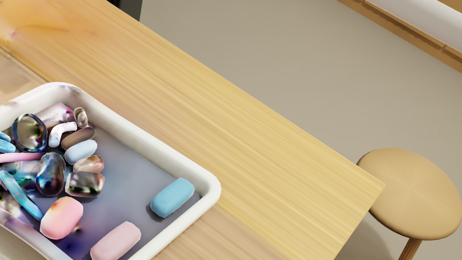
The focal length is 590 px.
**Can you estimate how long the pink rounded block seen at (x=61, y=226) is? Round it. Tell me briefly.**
6 centimetres or so.

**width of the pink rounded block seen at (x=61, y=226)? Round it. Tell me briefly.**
roughly 4 centimetres

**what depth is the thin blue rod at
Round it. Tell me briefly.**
79 centimetres from the camera.

